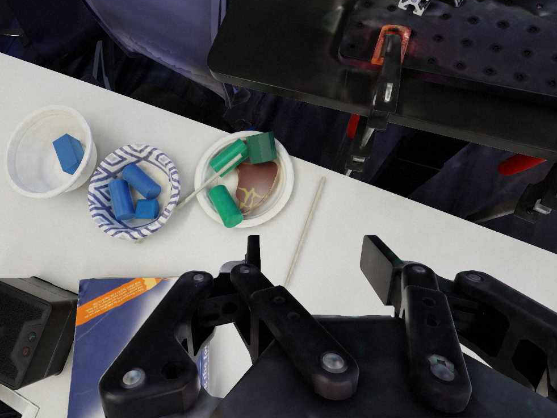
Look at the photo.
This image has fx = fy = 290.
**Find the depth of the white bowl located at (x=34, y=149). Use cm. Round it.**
About 46 cm

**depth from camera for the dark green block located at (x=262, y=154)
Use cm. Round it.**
About 42 cm

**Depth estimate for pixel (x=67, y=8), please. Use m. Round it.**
About 1.01 m

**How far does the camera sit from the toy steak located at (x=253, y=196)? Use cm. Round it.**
About 43 cm

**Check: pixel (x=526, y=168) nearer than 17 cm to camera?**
Nope

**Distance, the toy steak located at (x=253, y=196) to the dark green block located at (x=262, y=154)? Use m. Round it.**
About 0.06 m

